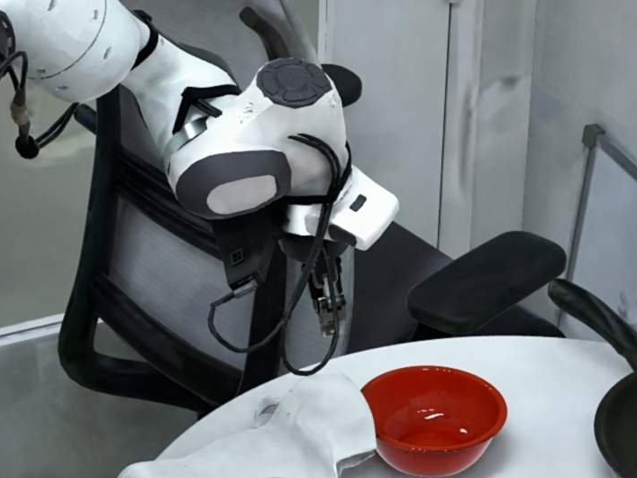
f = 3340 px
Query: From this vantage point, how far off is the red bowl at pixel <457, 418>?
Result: about 3.69 m
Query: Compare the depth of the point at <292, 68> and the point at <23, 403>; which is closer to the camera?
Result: the point at <292, 68>
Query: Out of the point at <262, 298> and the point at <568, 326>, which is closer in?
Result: the point at <262, 298>
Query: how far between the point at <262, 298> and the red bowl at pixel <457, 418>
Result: about 0.39 m
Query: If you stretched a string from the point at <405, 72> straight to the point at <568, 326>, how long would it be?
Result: about 0.43 m
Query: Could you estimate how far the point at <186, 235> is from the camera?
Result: about 4.11 m
